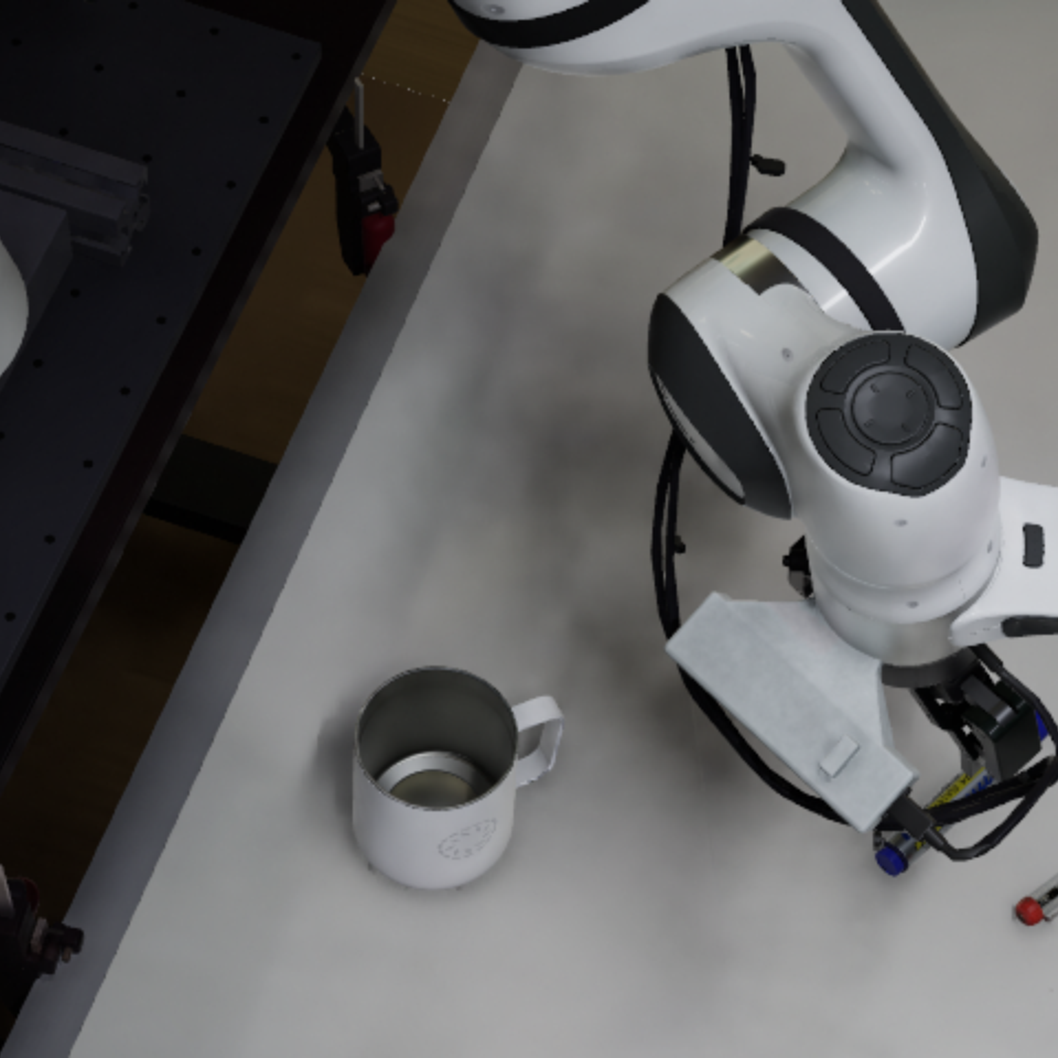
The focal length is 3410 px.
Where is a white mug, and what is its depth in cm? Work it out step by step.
Location: (463, 728)
Edge pixels: (410, 888), (476, 674)
Apparent size = sqrt((476 - 410)^2 + (888 - 674)^2) = 224 px
Physical size: about 12.1 cm
Depth = focal length * physical size / apparent size = 3410 * 12.1 / 224 = 184.2 cm
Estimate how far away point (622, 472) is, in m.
1.944
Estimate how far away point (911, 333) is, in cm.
141.7
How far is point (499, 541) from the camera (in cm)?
191.0
